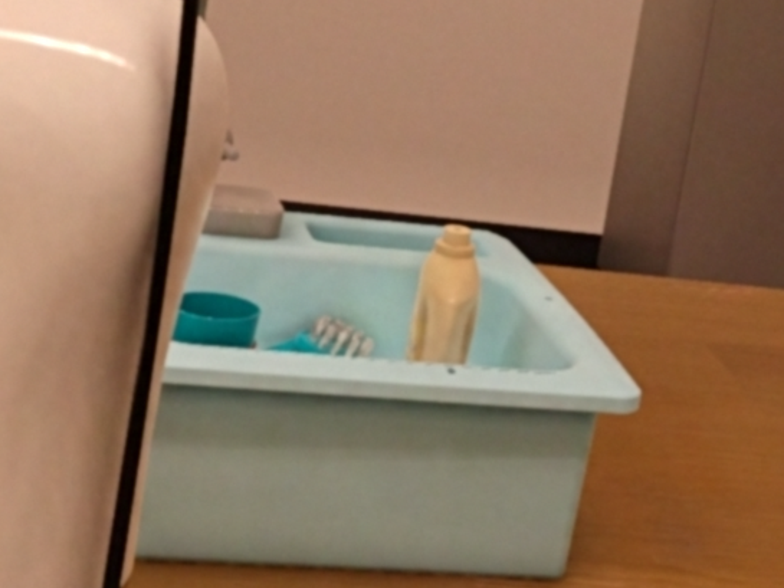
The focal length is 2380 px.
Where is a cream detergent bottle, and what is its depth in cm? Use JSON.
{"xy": [450, 259], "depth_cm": 114.1}
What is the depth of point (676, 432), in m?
1.346
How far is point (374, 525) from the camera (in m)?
1.069
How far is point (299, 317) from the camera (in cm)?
121.7
